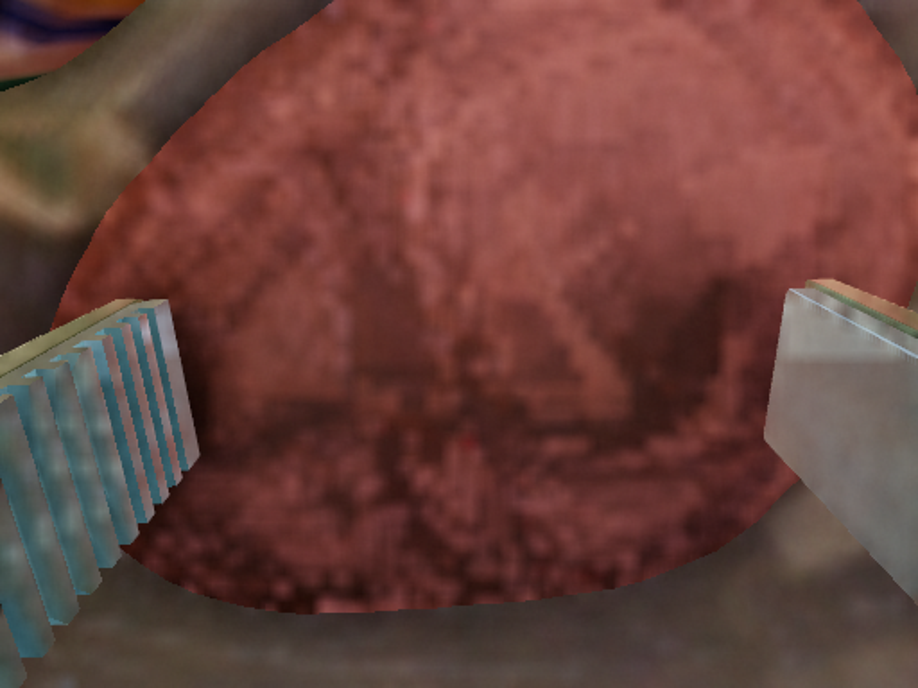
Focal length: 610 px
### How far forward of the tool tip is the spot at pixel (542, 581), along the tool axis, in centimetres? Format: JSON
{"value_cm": 1.4}

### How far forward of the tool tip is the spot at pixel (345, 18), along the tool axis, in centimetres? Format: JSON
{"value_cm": 2.0}

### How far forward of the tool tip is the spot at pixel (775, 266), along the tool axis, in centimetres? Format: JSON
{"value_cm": 1.8}

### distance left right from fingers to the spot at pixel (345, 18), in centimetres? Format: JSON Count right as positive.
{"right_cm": -1.9}

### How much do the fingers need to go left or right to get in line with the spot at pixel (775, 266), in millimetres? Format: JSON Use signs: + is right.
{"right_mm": 48}

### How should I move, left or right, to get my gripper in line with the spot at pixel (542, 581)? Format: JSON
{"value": "right"}

